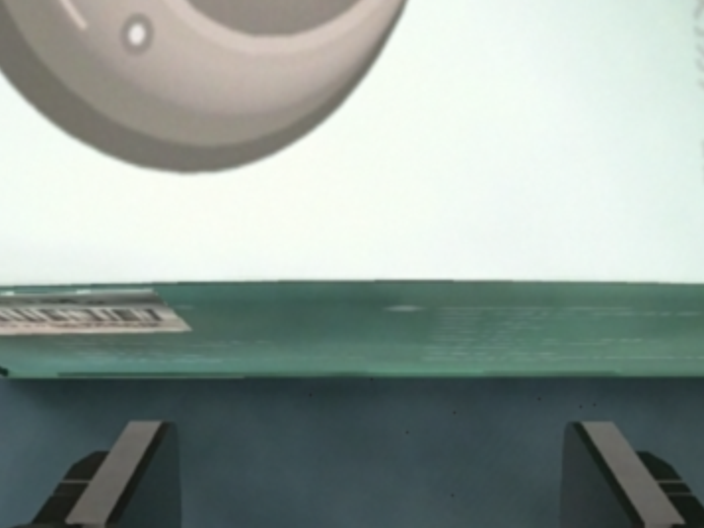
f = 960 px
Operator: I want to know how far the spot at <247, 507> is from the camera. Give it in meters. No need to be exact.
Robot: 0.21 meters.
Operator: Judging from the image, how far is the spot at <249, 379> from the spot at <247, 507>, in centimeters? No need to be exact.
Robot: 3 centimeters.
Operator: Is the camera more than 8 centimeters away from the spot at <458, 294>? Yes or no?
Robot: Yes.
